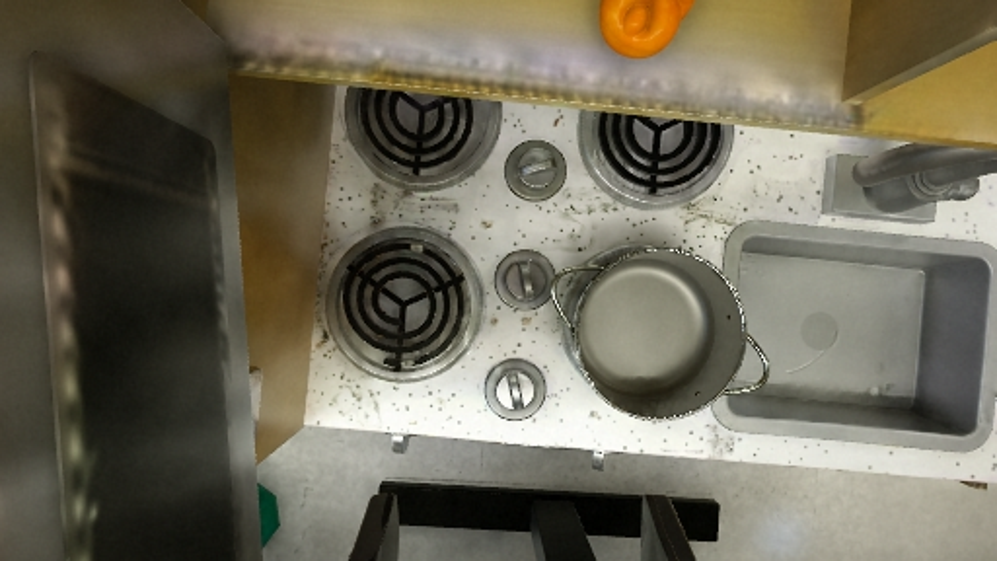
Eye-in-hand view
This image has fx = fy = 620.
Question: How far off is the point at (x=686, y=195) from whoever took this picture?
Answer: approx. 0.530 metres

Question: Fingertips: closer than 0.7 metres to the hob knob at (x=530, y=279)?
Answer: yes

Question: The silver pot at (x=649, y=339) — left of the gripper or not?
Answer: no

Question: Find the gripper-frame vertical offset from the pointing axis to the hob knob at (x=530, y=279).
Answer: 0.021 metres down

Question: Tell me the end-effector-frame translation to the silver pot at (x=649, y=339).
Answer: 0.122 metres to the right; 0.071 metres down; 0.343 metres forward

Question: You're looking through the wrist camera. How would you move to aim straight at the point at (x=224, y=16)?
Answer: 0.133 metres to the left; 0.154 metres up

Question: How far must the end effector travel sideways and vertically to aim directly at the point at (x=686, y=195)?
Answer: 0.156 metres to the right; 0.046 metres up

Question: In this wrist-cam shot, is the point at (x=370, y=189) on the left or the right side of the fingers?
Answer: left

